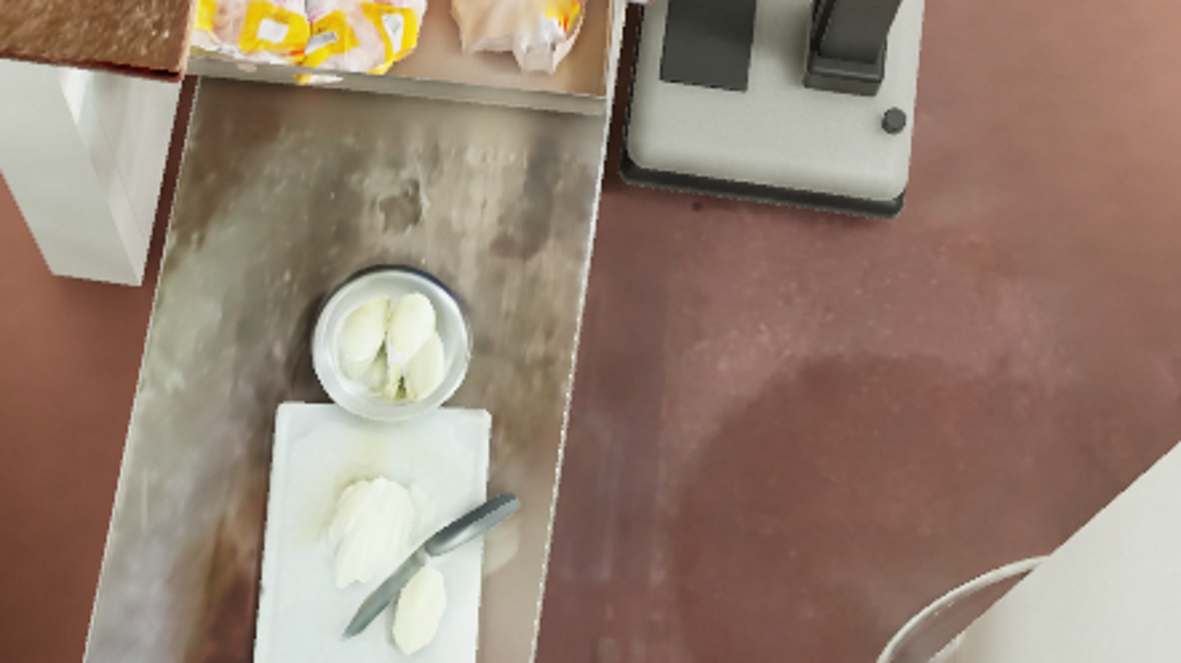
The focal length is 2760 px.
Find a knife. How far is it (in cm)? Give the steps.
Location: (509, 503)
Edges: (350, 620), (512, 492)
Span in pixels = √((512 − 350)² + (620 − 492)²) = 206 px
Actual span ≈ 27.0 cm
Depth = focal length × actual span ÷ span in pixels = 2760 × 27.0 ÷ 206 = 361.7 cm
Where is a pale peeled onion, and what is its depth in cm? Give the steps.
Location: (372, 330)
Edges: (347, 379), (375, 296)
Span in pixels = √((375 − 347)² + (379 − 296)²) = 88 px
Actual span ≈ 11.7 cm
Depth = focal length × actual span ÷ span in pixels = 2760 × 11.7 ÷ 88 = 367.0 cm
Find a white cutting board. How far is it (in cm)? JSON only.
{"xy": [396, 453], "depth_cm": 370.8}
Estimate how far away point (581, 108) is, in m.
3.88
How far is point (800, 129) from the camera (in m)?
4.63
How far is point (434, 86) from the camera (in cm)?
385.2
